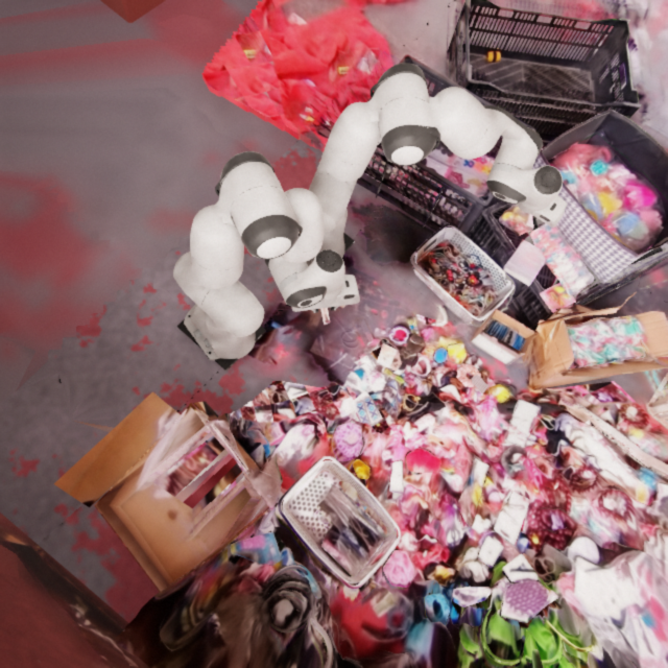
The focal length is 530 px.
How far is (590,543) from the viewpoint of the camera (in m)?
1.38

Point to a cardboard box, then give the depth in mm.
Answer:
(147, 537), 1389 mm

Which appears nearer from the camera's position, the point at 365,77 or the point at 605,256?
the point at 605,256

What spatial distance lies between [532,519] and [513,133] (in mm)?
1017

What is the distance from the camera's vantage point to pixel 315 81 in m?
1.93

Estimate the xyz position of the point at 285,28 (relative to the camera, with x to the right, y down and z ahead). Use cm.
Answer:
(-18.5, -116.4, 201.7)

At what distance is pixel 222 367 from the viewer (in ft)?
5.14

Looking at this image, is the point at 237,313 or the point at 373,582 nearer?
the point at 237,313

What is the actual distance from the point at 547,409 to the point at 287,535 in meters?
0.84

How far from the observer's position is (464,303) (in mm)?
1667

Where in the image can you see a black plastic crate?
(546, 78)

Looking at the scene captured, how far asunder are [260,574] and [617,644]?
85.8 centimetres

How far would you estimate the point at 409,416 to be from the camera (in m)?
1.51

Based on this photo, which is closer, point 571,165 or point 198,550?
point 198,550

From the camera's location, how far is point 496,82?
6.635 ft

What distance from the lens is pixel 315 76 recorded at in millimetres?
1934

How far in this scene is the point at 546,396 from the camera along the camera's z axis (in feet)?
5.31

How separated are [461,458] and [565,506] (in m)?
0.30

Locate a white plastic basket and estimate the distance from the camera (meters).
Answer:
(308,509), 1.460 meters

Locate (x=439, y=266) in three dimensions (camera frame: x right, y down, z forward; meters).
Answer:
(0.339, -0.216, 1.695)
